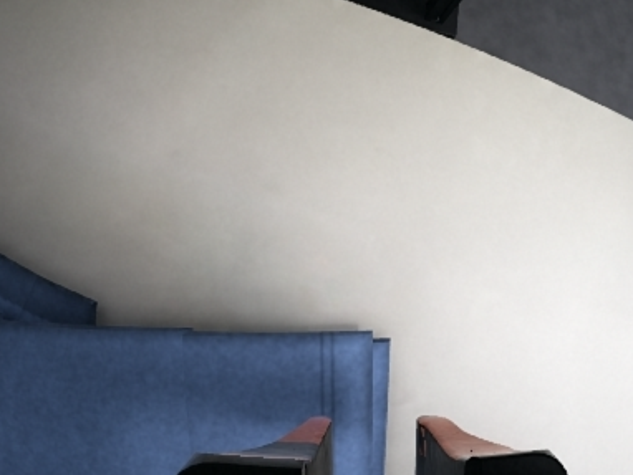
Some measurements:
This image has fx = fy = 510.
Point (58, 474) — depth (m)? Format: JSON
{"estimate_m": 0.163}
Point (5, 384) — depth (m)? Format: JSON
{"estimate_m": 0.160}
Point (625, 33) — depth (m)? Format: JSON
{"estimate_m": 0.997}
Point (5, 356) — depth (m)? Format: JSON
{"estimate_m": 0.160}
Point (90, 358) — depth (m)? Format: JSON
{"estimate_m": 0.167}
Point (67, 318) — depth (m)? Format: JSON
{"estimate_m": 0.175}
